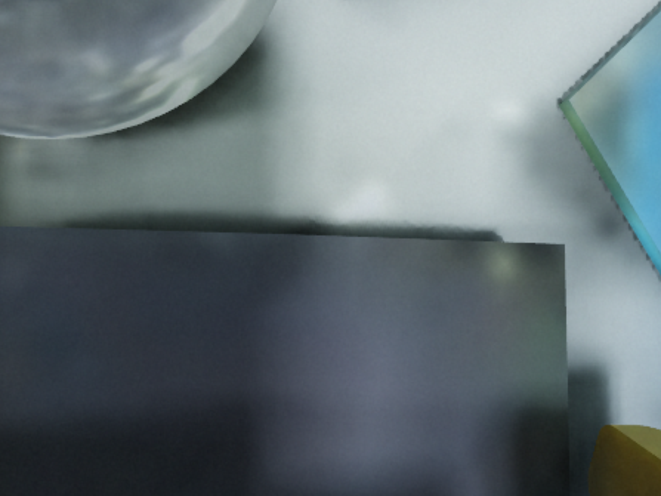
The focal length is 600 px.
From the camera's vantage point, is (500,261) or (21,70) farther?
(500,261)

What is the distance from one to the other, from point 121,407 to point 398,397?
1.62 inches

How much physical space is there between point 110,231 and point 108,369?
20mm

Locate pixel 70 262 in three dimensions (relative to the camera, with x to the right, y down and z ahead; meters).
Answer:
(-0.038, 0.002, 0.085)

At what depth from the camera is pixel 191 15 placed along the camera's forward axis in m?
0.070

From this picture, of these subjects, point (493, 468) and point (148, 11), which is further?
point (493, 468)

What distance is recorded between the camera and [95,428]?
8.6 cm

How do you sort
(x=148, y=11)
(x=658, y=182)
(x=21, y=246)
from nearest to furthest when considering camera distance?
(x=148, y=11)
(x=21, y=246)
(x=658, y=182)

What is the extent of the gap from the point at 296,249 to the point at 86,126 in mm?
39

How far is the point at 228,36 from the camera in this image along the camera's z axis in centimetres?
8.8

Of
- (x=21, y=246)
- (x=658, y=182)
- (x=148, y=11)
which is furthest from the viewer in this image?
(x=658, y=182)

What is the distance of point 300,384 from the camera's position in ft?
0.298

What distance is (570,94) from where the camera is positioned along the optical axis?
11.9 centimetres

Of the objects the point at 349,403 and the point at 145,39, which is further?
the point at 349,403

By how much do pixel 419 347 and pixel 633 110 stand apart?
6.6 cm

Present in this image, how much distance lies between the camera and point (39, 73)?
0.214 feet

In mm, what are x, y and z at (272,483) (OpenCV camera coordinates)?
(-9, 35, 90)

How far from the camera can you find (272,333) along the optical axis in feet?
0.296

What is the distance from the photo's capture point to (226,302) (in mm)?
89

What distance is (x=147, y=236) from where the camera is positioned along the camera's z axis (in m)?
0.087

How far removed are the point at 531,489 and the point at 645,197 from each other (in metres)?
0.060

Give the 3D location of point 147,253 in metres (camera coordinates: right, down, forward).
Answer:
(-0.027, 0.001, 0.087)
